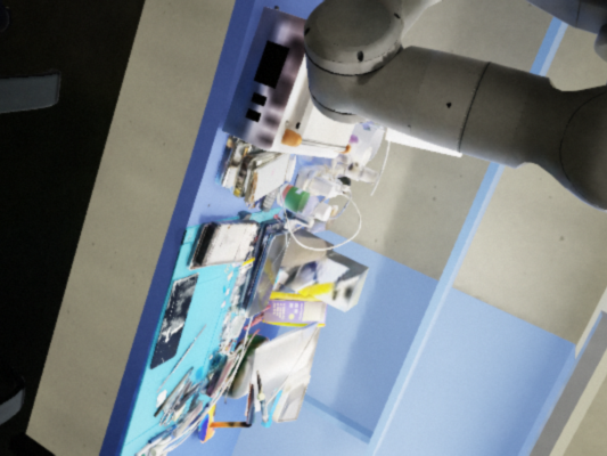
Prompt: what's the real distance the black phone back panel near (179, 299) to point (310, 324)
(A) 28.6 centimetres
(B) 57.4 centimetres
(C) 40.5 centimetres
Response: C

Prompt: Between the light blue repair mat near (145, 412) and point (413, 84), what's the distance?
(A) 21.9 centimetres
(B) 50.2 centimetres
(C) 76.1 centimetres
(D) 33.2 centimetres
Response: C

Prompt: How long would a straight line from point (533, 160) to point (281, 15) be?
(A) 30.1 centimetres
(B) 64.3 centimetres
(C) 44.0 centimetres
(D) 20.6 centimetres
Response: C

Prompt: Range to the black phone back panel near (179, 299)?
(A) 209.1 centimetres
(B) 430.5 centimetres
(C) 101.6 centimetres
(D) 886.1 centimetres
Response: C

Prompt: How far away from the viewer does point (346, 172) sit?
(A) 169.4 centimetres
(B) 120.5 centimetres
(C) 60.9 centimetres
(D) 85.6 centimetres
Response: B

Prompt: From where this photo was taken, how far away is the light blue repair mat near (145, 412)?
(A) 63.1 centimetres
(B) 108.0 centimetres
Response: B

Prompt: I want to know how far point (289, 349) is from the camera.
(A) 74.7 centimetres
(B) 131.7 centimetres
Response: B

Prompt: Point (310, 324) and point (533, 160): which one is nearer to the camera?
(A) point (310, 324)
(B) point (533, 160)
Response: B

